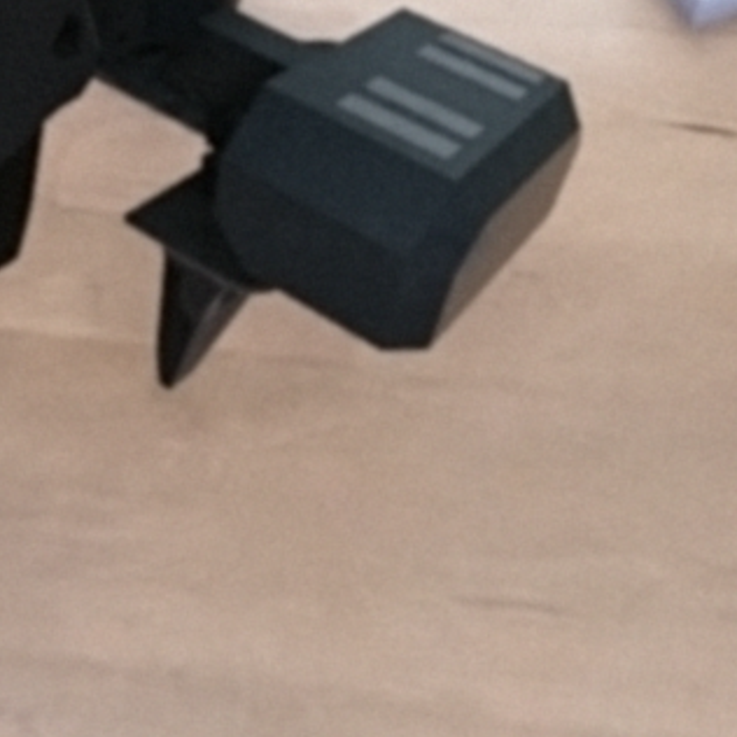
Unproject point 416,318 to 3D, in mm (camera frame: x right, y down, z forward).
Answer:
(7, -8, 140)

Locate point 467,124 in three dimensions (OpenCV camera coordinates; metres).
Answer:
(0.015, -0.037, 0.141)

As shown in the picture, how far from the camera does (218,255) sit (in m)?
0.157

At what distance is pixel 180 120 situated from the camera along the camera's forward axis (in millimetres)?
176

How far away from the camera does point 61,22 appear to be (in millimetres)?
112

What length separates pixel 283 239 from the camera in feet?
0.464

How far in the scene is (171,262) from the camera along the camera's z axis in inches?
7.22

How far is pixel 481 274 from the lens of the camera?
5.96 inches

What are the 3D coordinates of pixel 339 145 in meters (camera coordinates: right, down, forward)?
(-0.004, -0.033, 0.135)

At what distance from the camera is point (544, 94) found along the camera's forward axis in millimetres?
155

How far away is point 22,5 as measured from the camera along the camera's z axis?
0.105m

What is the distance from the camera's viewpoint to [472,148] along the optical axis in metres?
0.138
